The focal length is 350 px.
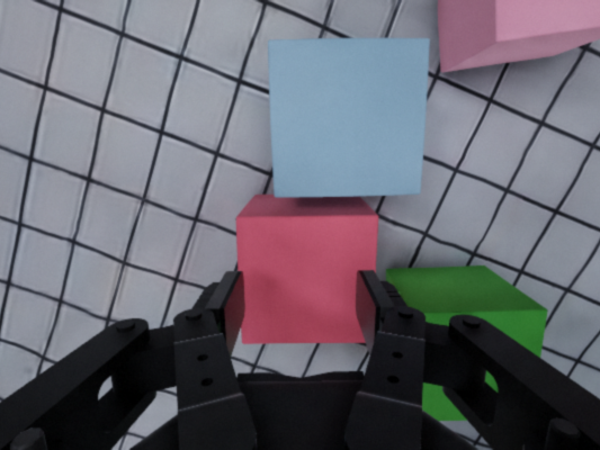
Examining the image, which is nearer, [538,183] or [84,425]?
[84,425]

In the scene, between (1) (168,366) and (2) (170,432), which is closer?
(2) (170,432)

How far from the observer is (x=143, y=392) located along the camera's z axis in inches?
4.15

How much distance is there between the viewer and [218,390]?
7.2cm

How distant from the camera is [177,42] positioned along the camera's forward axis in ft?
0.723

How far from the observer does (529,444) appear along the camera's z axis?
72 mm

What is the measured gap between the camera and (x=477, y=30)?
16.9 cm

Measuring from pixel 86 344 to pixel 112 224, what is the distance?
0.172 m

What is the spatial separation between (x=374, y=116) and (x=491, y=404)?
0.396 ft

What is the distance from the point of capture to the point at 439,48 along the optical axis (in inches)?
8.58

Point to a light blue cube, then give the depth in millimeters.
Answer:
(329, 90), 160 millimeters

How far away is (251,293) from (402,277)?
107 mm

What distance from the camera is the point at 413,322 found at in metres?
0.106

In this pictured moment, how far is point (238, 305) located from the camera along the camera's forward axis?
0.468 feet

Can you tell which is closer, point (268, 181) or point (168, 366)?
point (168, 366)

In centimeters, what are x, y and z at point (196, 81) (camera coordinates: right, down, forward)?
(-6.5, -9.0, 22.4)

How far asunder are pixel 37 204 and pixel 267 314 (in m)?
0.184

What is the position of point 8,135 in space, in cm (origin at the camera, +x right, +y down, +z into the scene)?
(-19.2, -5.9, 23.7)
